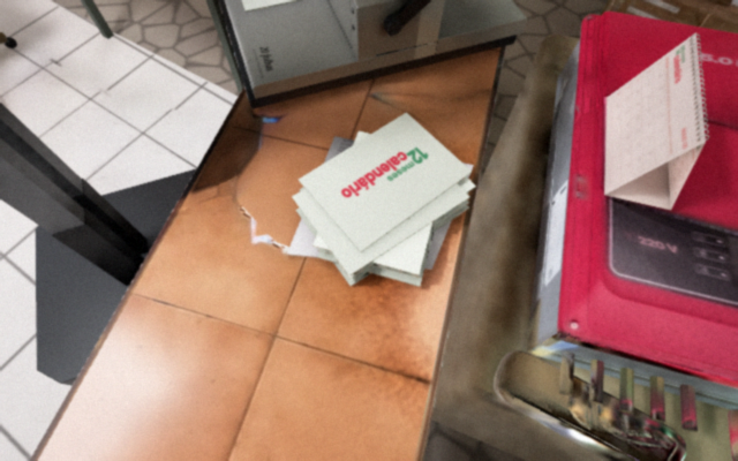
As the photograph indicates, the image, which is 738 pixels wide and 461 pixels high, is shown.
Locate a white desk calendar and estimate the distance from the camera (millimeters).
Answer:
(656,97), 563 millimeters

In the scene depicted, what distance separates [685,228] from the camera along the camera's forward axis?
1.846 feet

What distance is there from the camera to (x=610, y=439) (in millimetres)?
546

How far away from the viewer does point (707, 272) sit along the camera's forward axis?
535mm

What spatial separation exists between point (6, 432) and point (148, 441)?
51.36 inches

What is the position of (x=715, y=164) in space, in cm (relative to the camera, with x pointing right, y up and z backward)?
(51.5, 9.8, -61.0)

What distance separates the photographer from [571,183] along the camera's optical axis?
617 mm

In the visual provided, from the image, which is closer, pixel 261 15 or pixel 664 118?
pixel 664 118

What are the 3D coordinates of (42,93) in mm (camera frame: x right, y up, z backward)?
(-1566, 654, -1968)

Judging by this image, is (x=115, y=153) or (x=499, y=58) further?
(x=115, y=153)

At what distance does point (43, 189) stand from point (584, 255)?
1.021 meters

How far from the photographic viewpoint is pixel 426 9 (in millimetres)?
617

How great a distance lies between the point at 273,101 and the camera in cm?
67.3

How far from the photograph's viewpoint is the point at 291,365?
0.495 metres

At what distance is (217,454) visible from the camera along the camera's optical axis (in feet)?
1.479

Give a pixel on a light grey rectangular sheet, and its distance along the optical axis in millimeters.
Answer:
[299,243], 564 millimeters

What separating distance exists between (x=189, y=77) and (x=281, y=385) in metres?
1.968

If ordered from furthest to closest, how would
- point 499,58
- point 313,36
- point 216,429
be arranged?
point 499,58
point 313,36
point 216,429

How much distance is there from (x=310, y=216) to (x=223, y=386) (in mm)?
231
